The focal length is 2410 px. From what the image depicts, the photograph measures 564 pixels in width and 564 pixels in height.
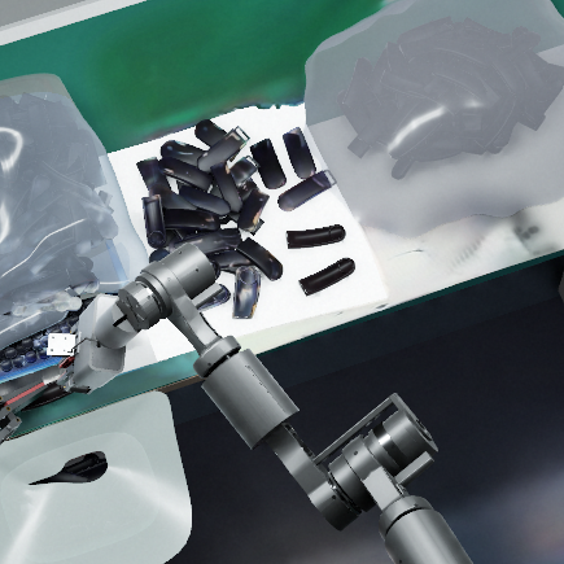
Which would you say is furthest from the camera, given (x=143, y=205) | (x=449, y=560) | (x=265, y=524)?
(x=265, y=524)

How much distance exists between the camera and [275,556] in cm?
385.2

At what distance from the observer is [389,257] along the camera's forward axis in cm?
325.4

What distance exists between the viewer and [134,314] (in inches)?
109.78

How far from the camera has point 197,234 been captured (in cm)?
322.0

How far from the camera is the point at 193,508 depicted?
388.2 centimetres

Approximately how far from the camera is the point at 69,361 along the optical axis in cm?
309.5

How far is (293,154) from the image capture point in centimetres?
329.7

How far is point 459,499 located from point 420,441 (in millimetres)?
1201

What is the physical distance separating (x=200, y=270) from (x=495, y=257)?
1.971 ft

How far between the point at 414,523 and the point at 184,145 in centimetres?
84.3

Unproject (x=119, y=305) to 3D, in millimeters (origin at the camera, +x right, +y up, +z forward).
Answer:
(-190, -27, 2814)

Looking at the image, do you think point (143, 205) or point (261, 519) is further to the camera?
point (261, 519)

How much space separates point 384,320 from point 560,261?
320 mm

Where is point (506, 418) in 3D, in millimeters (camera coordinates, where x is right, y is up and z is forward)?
(368, -224, 3952)

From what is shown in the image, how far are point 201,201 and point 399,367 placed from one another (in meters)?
0.840

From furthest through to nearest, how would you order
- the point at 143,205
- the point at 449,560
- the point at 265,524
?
the point at 265,524 > the point at 143,205 > the point at 449,560

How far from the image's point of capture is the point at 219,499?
3889 millimetres

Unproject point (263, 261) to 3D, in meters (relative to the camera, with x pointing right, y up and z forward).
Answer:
(-0.024, 0.028, 3.224)

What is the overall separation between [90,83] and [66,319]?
0.360 meters

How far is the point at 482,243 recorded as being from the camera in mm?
3264

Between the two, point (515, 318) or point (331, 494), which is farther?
point (515, 318)

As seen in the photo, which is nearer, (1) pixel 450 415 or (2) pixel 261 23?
(2) pixel 261 23
